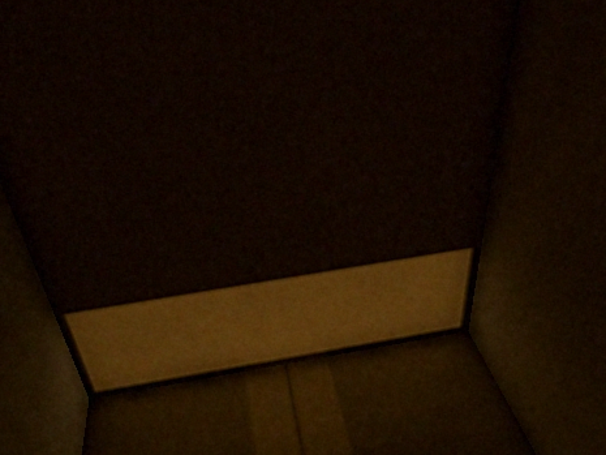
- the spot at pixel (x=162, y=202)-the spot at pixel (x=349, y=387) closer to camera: the spot at pixel (x=162, y=202)
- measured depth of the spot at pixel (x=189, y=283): 11.8 inches
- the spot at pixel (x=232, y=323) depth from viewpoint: 12.7 inches
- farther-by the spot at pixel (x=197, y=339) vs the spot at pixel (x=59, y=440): 1.7 inches
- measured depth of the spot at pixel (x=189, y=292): 11.9 inches
